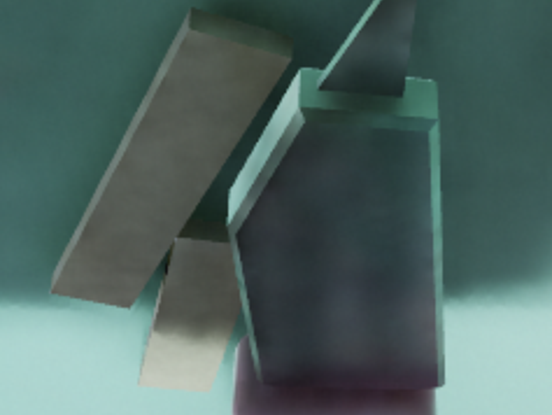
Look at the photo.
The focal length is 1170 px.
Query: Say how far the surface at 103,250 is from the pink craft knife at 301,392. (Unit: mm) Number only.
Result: 27
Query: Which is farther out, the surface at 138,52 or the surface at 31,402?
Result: surface at 31,402
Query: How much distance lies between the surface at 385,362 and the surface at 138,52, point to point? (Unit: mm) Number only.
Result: 28
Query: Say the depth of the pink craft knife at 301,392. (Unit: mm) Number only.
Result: 82
